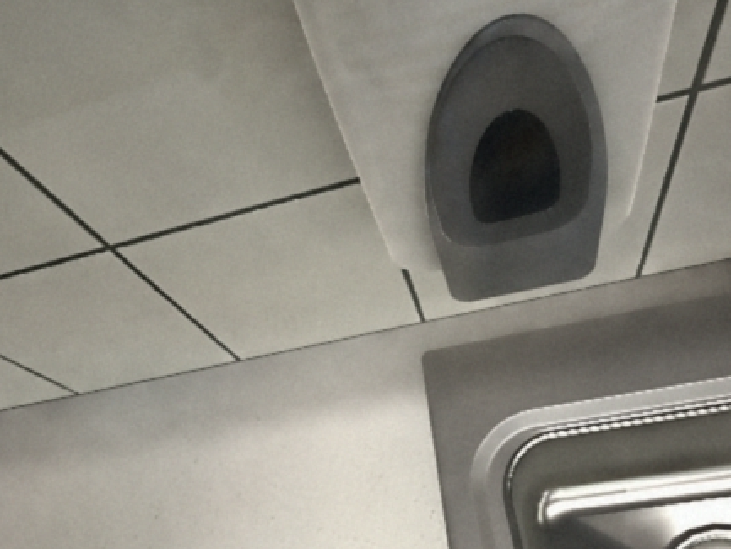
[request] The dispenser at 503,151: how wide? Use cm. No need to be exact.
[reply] About 7 centimeters
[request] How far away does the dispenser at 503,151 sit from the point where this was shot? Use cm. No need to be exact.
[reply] About 18 centimeters
